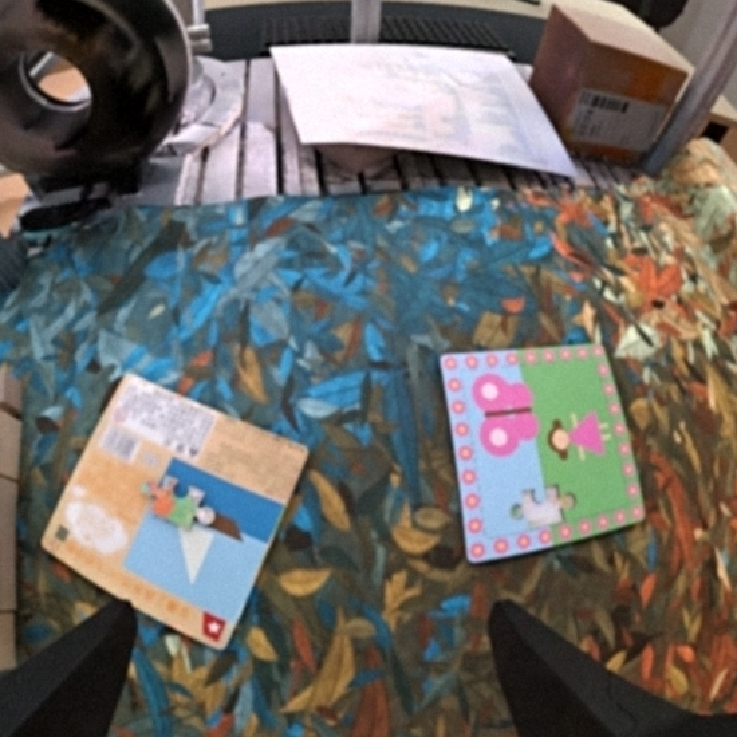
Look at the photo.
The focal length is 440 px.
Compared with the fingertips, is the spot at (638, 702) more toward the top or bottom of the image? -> The spot at (638, 702) is closer to the bottom edge than the fingertips.
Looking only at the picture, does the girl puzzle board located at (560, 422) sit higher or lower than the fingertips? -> The girl puzzle board located at (560, 422) is higher in the picture.
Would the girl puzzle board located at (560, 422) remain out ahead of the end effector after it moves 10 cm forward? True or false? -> True.
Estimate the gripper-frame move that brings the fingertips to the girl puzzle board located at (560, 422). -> Using the gripper's own axes, the move from the fingertips to the girl puzzle board located at (560, 422) is 18.0 cm to the right, 3.8 cm down and 19.3 cm forward.
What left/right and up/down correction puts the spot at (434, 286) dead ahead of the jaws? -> Jog 9.8 cm to the right and 5.1 cm up.
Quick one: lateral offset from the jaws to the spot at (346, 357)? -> That's 2.4 cm to the right.
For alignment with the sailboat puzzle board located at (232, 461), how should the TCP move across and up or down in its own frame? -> In the gripper frame, pointing the fingers straight at the sailboat puzzle board located at (232, 461) calls for a shift of 5.3 cm to the left and 5.4 cm down.
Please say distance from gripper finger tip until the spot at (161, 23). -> The spot at (161, 23) is 37.1 cm away.
